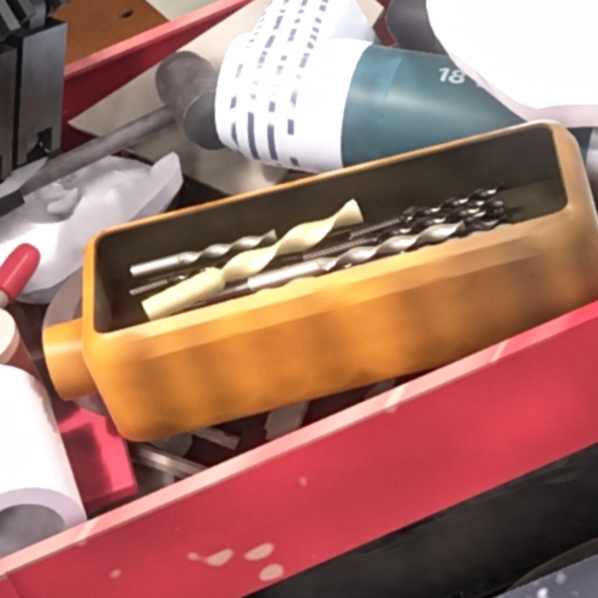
Question: Please report the distance between the lens and the surface at <4, 454>. (in millimetres) Reply in plain English.
Answer: In camera coordinates, the surface at <4, 454> has a depth of 1017 mm.

Question: distance camera the surface at <499, 516>
(in millimetres) Reply in plain English.
Answer: Along the camera's viewing axis, the surface at <499, 516> is 1337 mm out.

Question: What's the distance from my viewpoint to the surface at <141, 244> (millimetres)? Reply in plain English.
Answer: The camera's distance to the surface at <141, 244> comes out to 1098 mm.

Question: Quick check: how far is the surface at <4, 454> from the surface at <499, 516> (millimetres)? Reply in plain English.
Answer: A string stretched from the surface at <4, 454> to the surface at <499, 516> would measure 400 mm.

Question: Give the depth of the surface at <543, 460> relative to the camera. (in millimetres) Reply in plain English.
Answer: The camera's distance to the surface at <543, 460> comes out to 1064 mm.

Question: Based on this photo, what's the distance between the surface at <141, 244> and the surface at <153, 128> (millimetres)? Reply in plain English.
Answer: The segment joining the surface at <141, 244> and the surface at <153, 128> has a length of 113 mm.

Question: Next, the distance between the surface at <297, 243> and the surface at <66, 347>. (in millimetres) Reply in plain English.
Answer: Measured in 3D, the distance from the surface at <297, 243> to the surface at <66, 347> is 111 mm.

